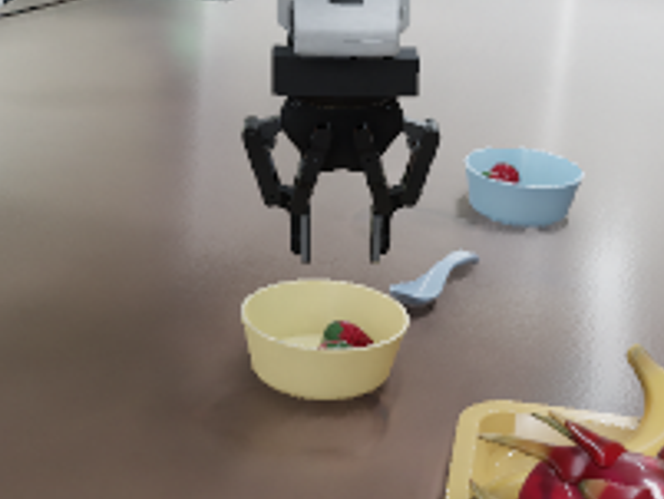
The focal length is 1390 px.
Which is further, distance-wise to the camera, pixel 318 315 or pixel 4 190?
pixel 4 190

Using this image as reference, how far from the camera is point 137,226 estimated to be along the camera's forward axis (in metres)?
1.262

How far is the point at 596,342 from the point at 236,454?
1.100 ft

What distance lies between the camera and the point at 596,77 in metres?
1.894

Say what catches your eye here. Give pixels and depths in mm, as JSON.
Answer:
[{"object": "blue bowl", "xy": [540, 193], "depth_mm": 1303}, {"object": "yellow bowl", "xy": [295, 368], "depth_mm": 966}, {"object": "light blue spoon", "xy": [414, 292], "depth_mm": 1155}]

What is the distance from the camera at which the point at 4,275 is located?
114.5 cm

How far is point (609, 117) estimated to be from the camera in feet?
5.623

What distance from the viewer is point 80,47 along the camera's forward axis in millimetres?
1804

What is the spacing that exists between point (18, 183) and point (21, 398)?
41.5 centimetres

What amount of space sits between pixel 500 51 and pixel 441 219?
0.717 metres

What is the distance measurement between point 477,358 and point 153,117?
0.627 metres

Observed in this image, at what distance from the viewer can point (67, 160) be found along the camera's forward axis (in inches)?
55.47

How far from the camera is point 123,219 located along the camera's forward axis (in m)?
1.274

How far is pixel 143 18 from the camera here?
1980 millimetres

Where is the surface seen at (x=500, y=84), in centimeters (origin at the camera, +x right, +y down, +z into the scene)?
(22.1, -21.8, 181.7)

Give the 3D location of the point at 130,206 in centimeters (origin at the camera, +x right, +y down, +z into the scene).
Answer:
(-18.2, -4.0, 130.5)
